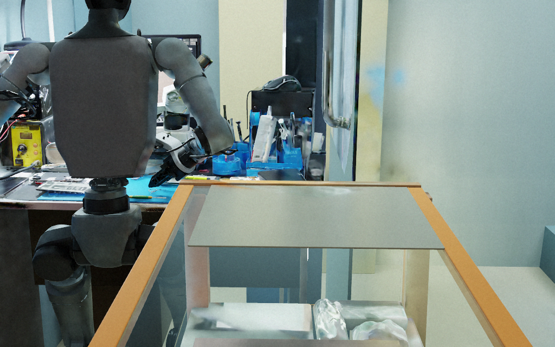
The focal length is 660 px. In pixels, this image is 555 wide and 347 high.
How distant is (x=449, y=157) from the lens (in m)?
2.869

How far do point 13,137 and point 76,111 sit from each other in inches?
21.71

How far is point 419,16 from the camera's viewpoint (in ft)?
8.908

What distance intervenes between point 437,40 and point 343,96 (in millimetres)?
1019

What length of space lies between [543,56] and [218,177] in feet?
5.619

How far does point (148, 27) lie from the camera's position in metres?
2.741

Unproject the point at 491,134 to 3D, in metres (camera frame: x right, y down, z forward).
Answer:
(0.922, -0.169, 2.840)

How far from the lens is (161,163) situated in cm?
178.8

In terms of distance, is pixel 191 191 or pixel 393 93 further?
pixel 393 93

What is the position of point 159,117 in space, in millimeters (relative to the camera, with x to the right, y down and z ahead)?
(-330, -155, 1846)

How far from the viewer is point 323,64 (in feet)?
5.442

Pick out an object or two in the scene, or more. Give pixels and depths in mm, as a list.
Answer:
- white glue tube (266,128): 1740 mm
- dark grey mouse (280,84): 1796 mm

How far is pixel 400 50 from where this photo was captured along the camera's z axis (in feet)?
9.030

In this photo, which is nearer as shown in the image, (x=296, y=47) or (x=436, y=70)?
(x=296, y=47)

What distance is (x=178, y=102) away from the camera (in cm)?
172.1

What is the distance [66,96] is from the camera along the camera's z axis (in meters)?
1.318

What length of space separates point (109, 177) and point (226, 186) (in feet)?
0.927

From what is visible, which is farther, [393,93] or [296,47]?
[393,93]
